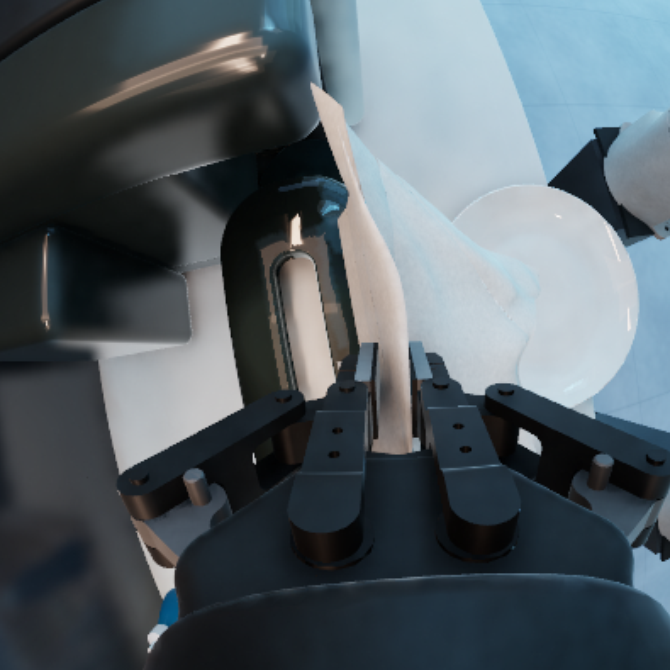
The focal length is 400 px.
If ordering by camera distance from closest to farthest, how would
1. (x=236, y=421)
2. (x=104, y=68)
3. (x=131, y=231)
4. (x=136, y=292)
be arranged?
(x=236, y=421), (x=104, y=68), (x=131, y=231), (x=136, y=292)

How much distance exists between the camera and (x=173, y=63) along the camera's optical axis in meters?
0.15

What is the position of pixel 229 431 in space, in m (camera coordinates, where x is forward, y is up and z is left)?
(0.100, -0.025, 0.027)

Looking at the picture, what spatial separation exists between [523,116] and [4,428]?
70.2cm

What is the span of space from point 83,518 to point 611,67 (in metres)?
2.21

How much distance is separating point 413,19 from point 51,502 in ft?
2.53

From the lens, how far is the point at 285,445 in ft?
0.37

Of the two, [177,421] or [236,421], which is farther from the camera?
[177,421]

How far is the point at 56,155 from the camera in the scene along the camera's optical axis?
0.18 meters

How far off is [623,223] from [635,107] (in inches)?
55.53

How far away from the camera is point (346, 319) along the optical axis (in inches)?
10.24

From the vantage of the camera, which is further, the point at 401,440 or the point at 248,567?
the point at 401,440

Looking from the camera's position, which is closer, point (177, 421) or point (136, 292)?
point (136, 292)

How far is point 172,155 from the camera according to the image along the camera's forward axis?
0.21 meters

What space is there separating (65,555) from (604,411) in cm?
150.9

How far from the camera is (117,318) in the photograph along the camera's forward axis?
31.8cm

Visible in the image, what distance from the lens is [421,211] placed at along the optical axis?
0.19 meters

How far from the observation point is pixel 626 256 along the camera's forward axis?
376 millimetres

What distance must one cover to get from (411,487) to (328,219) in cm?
21.7

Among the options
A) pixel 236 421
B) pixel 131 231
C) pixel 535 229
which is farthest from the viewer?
pixel 535 229

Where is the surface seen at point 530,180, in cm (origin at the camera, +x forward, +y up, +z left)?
(42.6, 18.9, -23.5)

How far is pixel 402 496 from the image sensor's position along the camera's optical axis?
7.5 cm

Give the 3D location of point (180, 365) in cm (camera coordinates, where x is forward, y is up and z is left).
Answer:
(47.5, -3.9, 19.1)
